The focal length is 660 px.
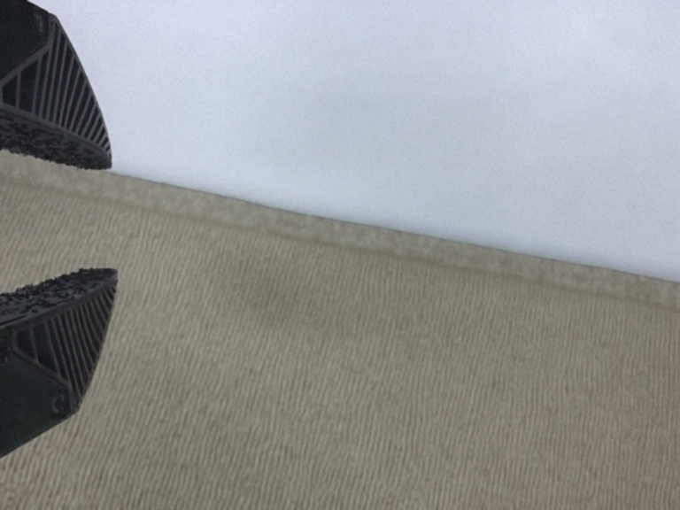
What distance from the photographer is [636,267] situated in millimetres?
279

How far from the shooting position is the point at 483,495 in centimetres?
24.5

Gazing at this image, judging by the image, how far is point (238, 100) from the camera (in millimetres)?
273

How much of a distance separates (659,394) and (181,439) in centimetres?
18.7

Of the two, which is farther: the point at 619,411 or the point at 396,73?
the point at 396,73

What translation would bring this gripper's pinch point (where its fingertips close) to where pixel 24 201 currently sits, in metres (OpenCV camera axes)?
(-0.046, -0.009, 0.051)

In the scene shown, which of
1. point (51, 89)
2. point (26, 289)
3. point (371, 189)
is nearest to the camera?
point (51, 89)

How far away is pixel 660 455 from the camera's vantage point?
258 millimetres

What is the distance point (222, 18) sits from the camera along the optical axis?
0.280m

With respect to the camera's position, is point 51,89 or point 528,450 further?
point 528,450

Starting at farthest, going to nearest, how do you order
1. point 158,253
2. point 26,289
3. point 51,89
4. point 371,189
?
1. point 371,189
2. point 158,253
3. point 26,289
4. point 51,89

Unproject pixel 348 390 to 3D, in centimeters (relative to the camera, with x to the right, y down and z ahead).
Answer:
(0.3, 5.1, 24.8)

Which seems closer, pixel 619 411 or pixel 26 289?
pixel 26 289

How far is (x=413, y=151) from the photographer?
278 mm

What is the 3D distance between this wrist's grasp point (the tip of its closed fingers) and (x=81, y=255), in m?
0.055

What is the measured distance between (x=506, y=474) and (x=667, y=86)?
0.619 feet

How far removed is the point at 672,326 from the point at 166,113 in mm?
224

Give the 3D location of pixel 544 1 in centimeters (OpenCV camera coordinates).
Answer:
(9.4, -11.6, 30.2)

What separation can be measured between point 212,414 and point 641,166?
0.210 metres

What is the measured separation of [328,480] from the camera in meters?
0.240

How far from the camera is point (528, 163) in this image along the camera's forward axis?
0.283 m

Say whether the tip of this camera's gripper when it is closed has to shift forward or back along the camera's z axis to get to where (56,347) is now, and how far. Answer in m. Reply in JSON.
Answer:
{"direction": "back", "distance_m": 0.050}

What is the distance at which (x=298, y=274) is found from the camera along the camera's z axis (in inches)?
10.02

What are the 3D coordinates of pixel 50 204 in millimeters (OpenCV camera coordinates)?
(-110, -19, 250)

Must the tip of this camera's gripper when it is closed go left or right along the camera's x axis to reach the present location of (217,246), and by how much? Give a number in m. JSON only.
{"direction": "right", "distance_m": 0.026}

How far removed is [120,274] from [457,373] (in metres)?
0.133

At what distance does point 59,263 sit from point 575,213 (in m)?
0.209
